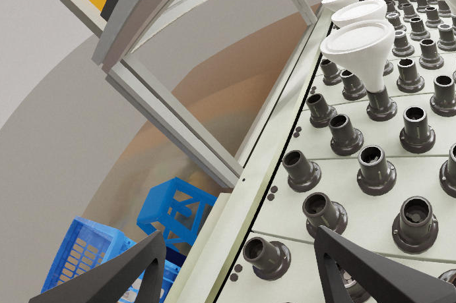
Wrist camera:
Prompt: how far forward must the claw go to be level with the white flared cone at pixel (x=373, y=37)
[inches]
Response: About 8.1 inches, forward only.

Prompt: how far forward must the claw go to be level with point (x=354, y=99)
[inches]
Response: About 13.1 inches, forward only.

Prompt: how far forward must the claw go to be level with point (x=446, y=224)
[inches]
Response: About 1.7 inches, forward only.

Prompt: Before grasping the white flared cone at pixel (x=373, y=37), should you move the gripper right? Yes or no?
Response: yes

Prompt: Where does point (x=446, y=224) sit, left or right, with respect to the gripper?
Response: I'm going with right.

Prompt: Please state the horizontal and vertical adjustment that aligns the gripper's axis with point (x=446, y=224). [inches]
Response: Move the gripper 9.4 inches right and 1.9 inches down.

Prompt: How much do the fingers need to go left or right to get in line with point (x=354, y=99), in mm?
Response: 240 millimetres right, roughly.

